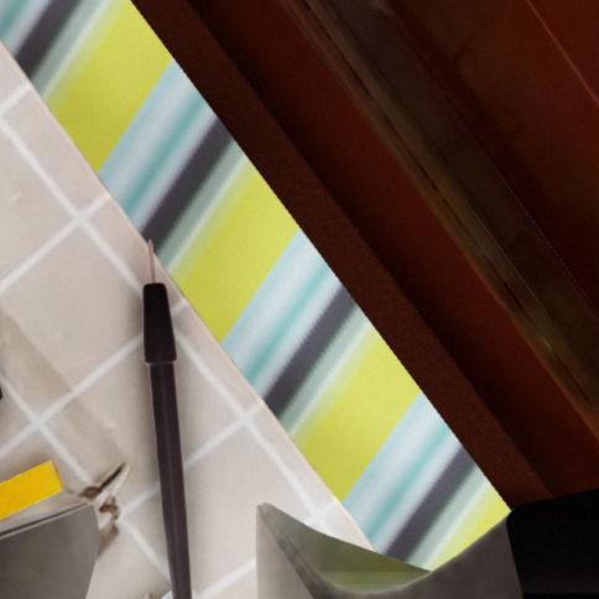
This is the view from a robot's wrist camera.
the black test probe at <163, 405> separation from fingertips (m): 0.05
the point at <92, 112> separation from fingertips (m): 0.34
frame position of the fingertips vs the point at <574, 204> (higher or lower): lower
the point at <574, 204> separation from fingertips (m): 0.26
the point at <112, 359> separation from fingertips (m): 0.07
